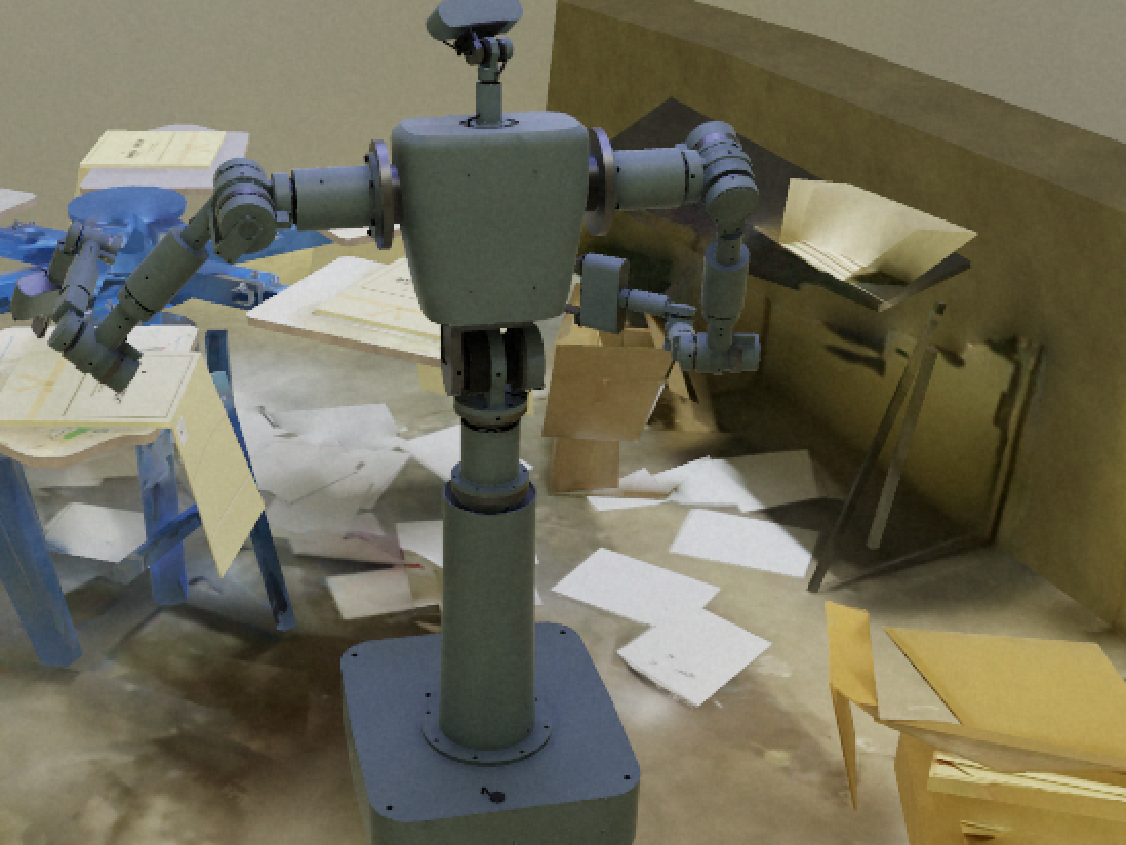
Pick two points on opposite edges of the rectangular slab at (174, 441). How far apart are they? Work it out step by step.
Real size ≈ 52.3 cm
Edges: (34, 350), (262, 499)
Apparent size = √((262 − 34)² + (499 − 350)²) = 272 px
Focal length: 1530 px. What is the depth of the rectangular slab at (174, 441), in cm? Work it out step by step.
Distance from the camera = focal length × real size ÷ apparent size = 1530 × 52.3 ÷ 272 = 294.2 cm
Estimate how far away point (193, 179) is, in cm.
386.5
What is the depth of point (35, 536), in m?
3.517
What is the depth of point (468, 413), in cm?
250.9
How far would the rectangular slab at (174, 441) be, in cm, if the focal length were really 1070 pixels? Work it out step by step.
Distance from the camera = focal length × real size ÷ apparent size = 1070 × 52.3 ÷ 272 = 205.7 cm
